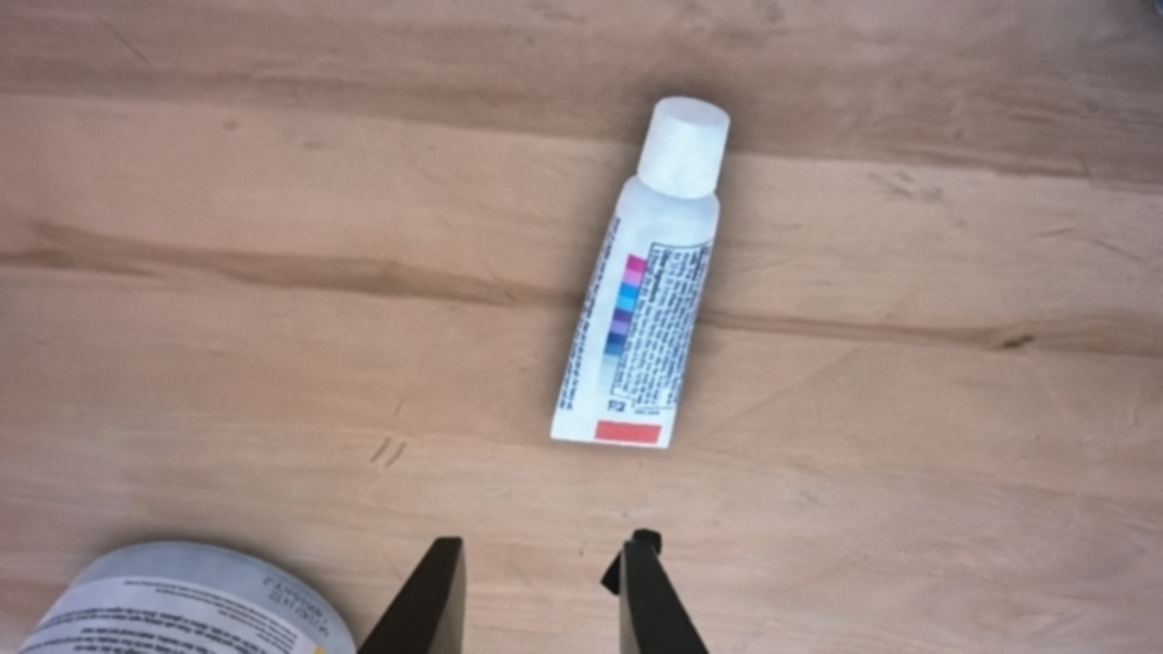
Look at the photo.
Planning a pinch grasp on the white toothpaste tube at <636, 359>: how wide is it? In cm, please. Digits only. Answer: 2.7
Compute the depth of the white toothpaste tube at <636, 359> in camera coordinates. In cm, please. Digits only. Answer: 17.7
